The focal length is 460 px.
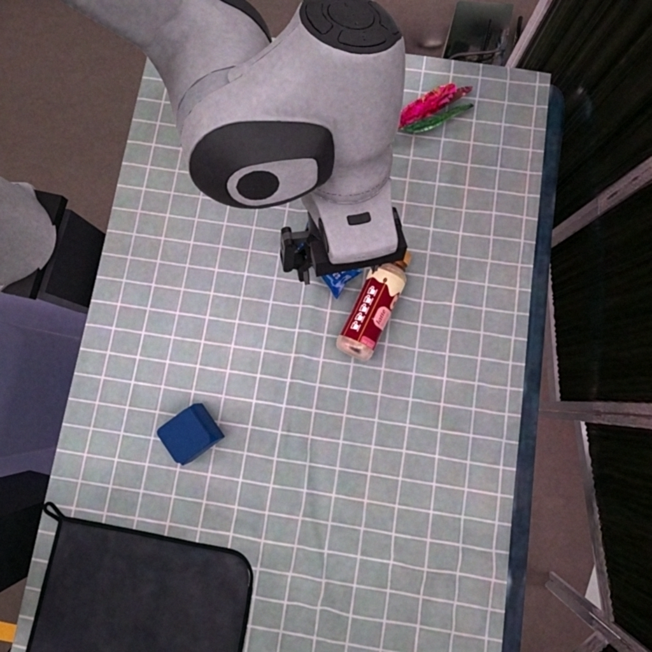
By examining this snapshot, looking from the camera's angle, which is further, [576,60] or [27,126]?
[27,126]

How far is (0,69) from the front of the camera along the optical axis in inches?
63.91

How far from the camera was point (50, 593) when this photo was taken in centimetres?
65.2

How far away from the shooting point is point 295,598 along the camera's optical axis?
2.120 ft

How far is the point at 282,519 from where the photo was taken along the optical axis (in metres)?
0.659

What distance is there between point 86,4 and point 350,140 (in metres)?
0.201

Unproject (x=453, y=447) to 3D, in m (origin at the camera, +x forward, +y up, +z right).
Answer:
(0.672, -0.177, 0.185)

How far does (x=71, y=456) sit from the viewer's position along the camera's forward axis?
0.682 meters

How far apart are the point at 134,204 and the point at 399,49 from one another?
55.9cm

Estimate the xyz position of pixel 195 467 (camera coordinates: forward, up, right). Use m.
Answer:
(0.676, -0.208, -0.192)

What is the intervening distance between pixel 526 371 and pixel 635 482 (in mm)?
493

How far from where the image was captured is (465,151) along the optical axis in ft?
2.436

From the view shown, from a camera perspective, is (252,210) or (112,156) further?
(112,156)

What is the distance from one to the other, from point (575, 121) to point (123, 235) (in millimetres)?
952

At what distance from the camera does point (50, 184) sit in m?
1.552

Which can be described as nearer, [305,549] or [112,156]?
[305,549]

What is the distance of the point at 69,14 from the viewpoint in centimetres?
165.1
